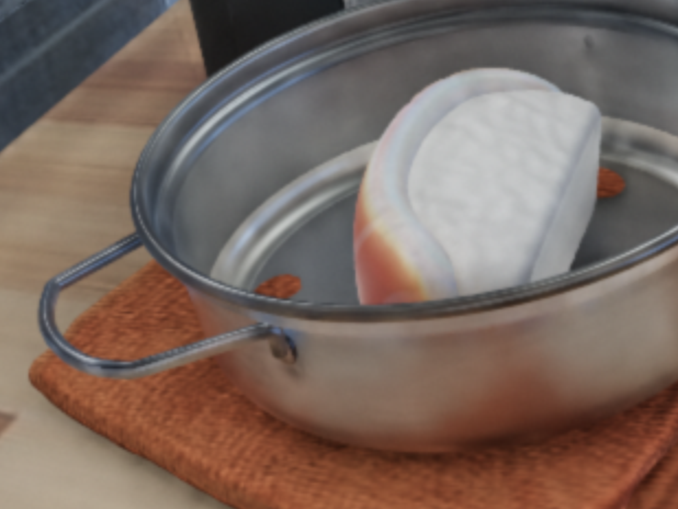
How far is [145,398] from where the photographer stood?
23.2 cm

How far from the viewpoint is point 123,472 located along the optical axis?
230 mm

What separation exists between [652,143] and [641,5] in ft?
0.08

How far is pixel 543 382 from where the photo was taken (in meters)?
0.20

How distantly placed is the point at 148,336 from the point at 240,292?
55 mm

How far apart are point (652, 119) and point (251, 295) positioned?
94mm

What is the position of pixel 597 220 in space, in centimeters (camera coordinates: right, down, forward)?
(4.3, -0.6, 24.6)

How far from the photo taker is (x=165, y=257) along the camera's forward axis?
206 millimetres

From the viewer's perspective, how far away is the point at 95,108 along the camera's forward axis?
0.34 meters

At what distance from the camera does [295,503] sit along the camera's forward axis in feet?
0.67

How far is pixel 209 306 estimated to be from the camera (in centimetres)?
21.2

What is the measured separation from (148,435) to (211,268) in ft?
0.11

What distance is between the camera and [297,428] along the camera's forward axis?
21.8 cm

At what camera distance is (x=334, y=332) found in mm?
191

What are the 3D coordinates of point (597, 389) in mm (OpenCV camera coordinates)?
(34, 18, 198)

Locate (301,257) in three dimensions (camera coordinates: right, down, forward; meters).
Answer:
(-0.006, 0.001, 0.255)
